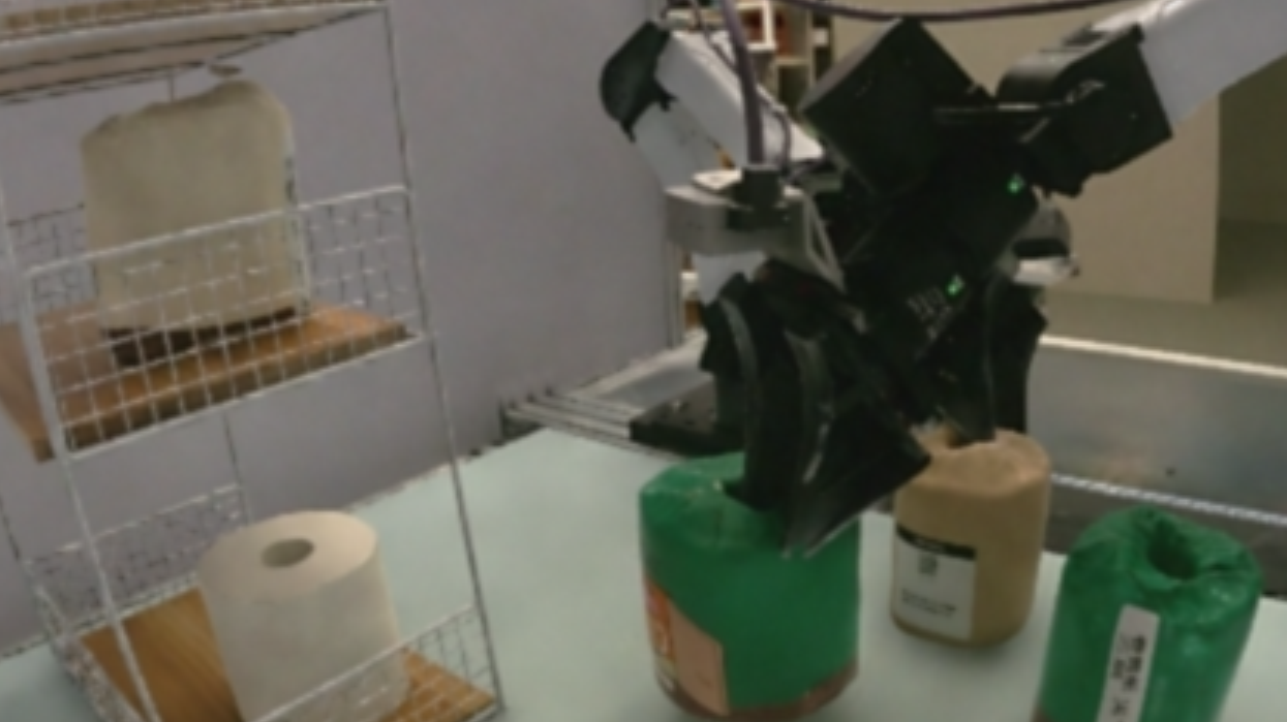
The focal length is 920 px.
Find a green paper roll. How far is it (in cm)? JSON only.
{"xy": [742, 599], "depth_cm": 41.9}
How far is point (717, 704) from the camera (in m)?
0.444
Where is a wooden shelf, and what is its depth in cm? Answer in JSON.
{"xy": [85, 7], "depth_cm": 29.7}
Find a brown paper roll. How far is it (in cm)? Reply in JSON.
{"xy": [962, 519], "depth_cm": 52.4}
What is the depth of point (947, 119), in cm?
38.3
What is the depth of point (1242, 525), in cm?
63.3
